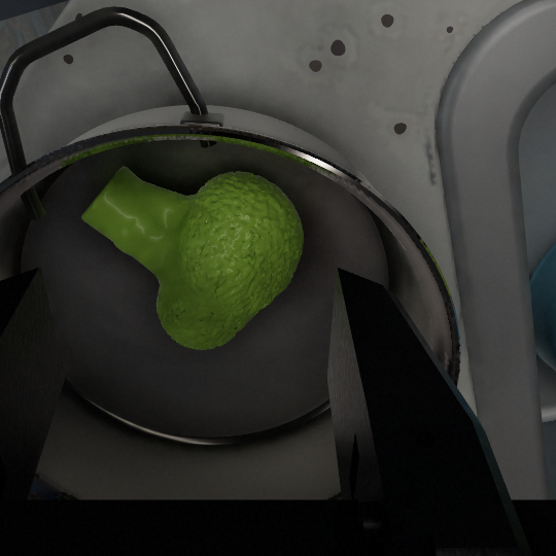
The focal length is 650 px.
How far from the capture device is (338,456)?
0.106m

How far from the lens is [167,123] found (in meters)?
0.109

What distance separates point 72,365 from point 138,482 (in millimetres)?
32

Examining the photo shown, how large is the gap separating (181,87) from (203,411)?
3.48 inches

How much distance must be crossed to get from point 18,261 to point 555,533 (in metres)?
0.115

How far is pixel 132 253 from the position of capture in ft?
0.413

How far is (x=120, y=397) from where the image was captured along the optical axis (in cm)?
16.1

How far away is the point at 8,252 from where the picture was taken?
0.453 ft

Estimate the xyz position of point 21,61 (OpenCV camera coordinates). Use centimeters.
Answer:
(-4.1, -3.5, 10.0)

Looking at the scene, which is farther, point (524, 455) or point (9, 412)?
point (524, 455)

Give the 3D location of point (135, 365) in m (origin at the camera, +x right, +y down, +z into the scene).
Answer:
(-0.035, 0.021, 0.156)

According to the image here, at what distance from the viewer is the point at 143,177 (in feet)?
0.434

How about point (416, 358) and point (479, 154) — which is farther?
point (479, 154)

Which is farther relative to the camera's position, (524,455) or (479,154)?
(524,455)

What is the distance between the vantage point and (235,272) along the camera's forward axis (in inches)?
4.67

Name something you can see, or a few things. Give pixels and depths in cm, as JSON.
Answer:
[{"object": "broccoli", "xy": [259, 239], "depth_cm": 11.9}]

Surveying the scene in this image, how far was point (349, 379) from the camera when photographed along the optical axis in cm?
9.3

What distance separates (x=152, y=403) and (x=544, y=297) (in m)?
0.136
